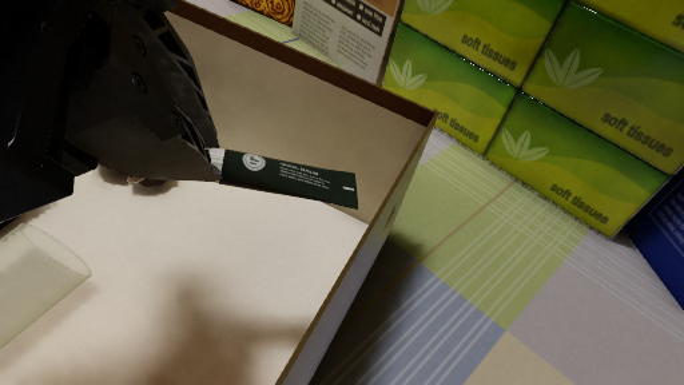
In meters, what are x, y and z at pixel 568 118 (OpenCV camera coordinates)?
(0.186, -0.061, 0.386)

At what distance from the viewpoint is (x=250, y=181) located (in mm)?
205

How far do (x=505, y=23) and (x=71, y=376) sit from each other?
385mm

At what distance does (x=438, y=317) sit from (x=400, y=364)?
4.8 centimetres

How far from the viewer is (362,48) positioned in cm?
49.1

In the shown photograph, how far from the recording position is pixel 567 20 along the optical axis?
0.349m

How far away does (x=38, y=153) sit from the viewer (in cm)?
8.7

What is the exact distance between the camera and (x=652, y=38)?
1.049 feet

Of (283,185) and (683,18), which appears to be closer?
(283,185)

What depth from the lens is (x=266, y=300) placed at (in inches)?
12.03

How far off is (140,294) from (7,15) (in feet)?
0.728

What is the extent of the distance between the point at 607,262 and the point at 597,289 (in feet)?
0.116

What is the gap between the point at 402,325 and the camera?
315 mm

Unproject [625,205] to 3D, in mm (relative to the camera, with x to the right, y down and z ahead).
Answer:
(234, 10, 388)

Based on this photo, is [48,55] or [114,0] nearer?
[48,55]

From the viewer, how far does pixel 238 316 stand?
294 mm

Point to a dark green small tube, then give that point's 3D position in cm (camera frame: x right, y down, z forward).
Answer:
(257, 170), at (-3.7, -1.0, 20.5)

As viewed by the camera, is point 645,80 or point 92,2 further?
point 645,80
